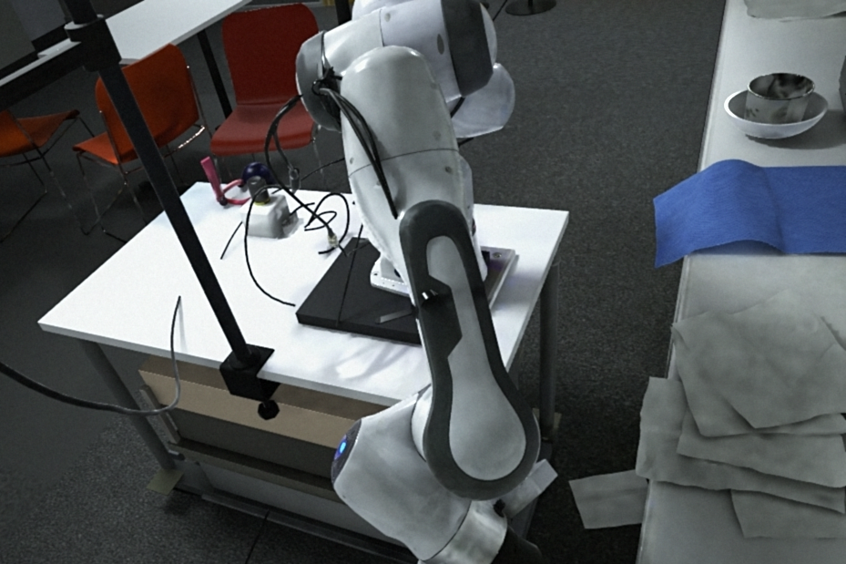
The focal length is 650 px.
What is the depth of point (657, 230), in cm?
111.4
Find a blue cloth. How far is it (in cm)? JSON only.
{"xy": [766, 205], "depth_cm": 101.4}
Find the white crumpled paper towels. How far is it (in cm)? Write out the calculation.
Position in the image: (774, 364)
Endpoints: (711, 379), (839, 344)
Apparent size = sqrt((839 - 711)**2 + (379 - 344)**2) = 133 px
Real size ~ 15.6 cm
Depth = focal length * real size / apparent size = 650 * 15.6 / 133 = 76.2 cm
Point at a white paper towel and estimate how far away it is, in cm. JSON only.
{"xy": [812, 463], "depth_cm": 67.8}
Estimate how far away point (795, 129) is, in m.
1.114
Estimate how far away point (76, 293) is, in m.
1.470
